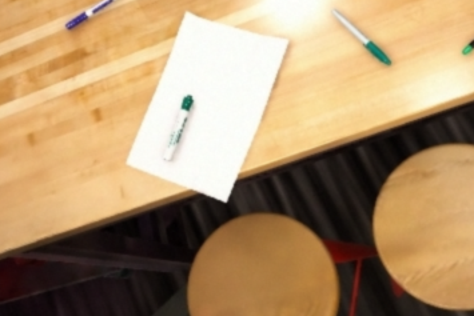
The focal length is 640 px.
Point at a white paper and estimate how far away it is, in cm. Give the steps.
Pixel: (211, 131)
Endpoints: (176, 183), (238, 28)
Span in the image = sqrt((238 - 176)**2 + (183 - 28)**2) = 167 px
Real span ~ 29.3 cm
Distance = focal length * real span / span in the image = 640 * 29.3 / 167 = 112.3 cm
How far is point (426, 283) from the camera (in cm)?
124.3
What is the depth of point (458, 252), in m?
1.240
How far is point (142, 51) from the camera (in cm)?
116.8
